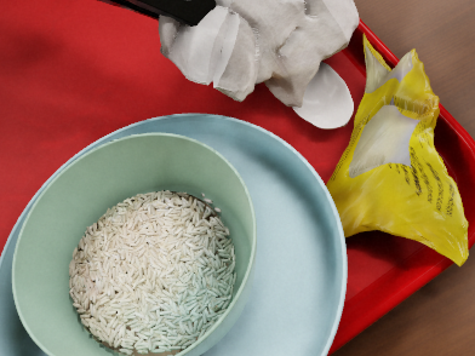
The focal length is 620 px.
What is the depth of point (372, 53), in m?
0.354
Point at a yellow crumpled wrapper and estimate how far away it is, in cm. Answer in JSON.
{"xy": [377, 164], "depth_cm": 32.4}
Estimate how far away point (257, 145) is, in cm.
34.8
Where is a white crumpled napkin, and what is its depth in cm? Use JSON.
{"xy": [270, 38], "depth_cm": 32.6}
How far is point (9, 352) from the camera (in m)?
0.313
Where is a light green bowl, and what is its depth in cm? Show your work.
Position in the image: (53, 251)
Edges: (13, 254), (256, 254)
Size in the image = 256 - 13 = 243 px
True size ≈ 11.8 cm
Depth = focal length × true size / size in the image = 620 × 11.8 / 243 = 30.1 cm
